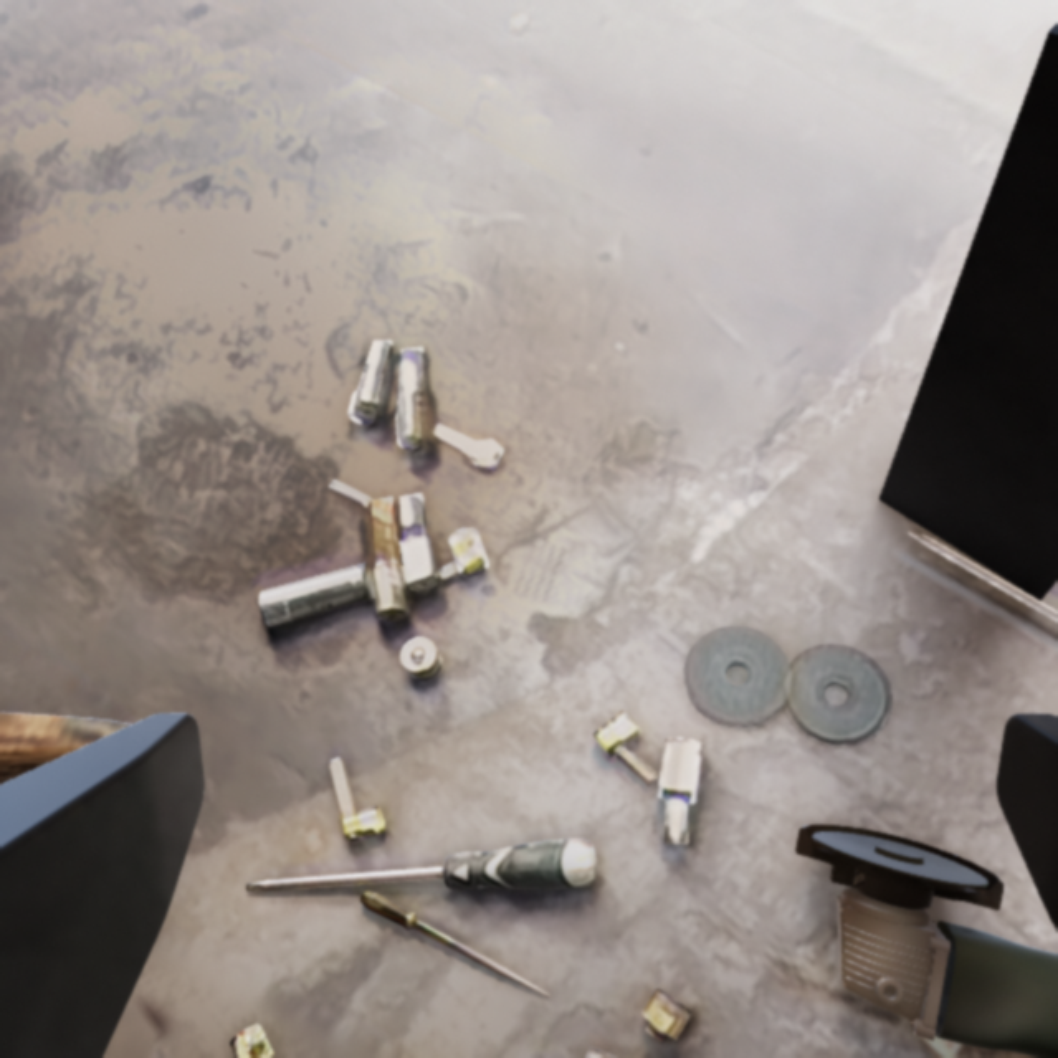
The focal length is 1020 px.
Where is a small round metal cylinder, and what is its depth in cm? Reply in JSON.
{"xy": [427, 655], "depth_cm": 79.3}
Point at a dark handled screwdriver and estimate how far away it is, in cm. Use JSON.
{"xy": [546, 870], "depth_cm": 69.4}
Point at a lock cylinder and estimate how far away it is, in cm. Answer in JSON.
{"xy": [629, 729], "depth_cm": 74.3}
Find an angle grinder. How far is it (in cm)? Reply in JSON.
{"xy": [873, 921], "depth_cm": 62.0}
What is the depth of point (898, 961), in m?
0.61
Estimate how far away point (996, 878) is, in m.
0.64
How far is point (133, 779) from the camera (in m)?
0.09
